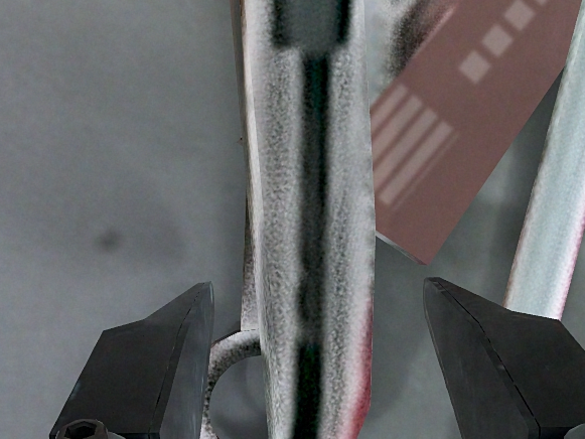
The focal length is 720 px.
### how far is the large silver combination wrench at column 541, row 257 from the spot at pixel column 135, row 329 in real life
3.9 in

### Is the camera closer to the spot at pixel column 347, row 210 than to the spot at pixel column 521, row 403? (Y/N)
N

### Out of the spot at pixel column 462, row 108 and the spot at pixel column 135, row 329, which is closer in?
the spot at pixel column 135, row 329

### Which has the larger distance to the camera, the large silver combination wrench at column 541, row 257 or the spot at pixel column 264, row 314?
the large silver combination wrench at column 541, row 257

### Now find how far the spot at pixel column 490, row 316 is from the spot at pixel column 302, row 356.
1.6 in

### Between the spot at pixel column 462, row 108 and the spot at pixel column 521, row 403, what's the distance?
3.6 in

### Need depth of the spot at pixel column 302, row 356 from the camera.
5.3 in

